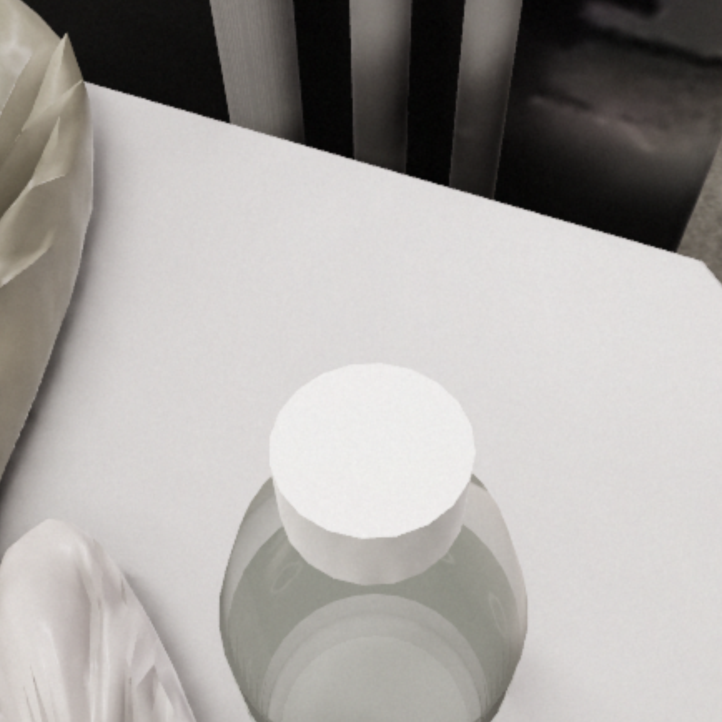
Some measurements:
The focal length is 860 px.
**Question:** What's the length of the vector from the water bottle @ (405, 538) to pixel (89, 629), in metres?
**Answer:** 0.148 m.

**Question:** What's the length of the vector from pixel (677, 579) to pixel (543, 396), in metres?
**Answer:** 0.082 m.

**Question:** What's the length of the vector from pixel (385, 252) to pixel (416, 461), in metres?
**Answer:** 0.254 m.

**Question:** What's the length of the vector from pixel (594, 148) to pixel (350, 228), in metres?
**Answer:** 0.163 m.

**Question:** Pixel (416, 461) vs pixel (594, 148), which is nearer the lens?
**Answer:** Pixel (416, 461).

